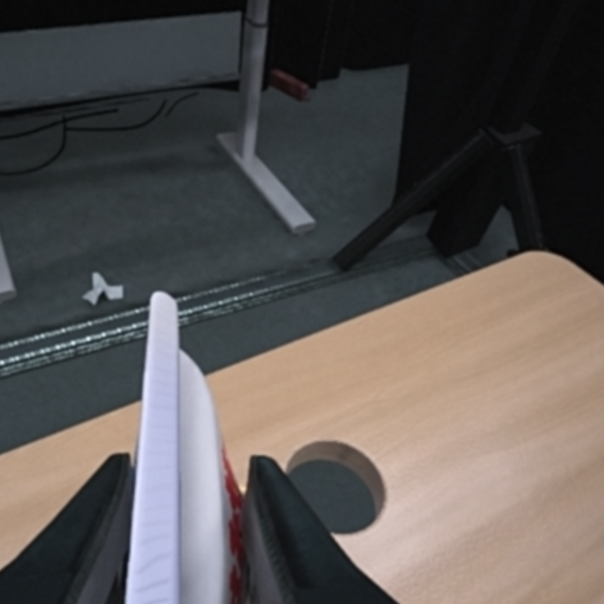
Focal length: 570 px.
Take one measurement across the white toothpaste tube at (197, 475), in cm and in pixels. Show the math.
True size ≈ 1.8 cm
Opposite edges: (132, 471), (236, 478)
Apparent size = √((236 - 132)² + (478 - 471)²) = 104 px
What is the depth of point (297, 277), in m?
1.301
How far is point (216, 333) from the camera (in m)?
1.211
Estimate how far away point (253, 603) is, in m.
0.087
